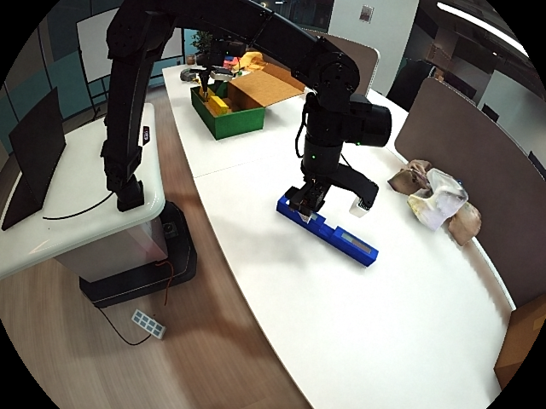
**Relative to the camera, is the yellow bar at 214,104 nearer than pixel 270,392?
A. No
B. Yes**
B. Yes

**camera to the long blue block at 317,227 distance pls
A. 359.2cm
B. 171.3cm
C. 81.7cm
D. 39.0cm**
D. 39.0cm

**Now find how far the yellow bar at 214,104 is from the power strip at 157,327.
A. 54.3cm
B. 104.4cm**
B. 104.4cm

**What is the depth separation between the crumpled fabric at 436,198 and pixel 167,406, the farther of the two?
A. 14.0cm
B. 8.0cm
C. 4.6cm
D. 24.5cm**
A. 14.0cm

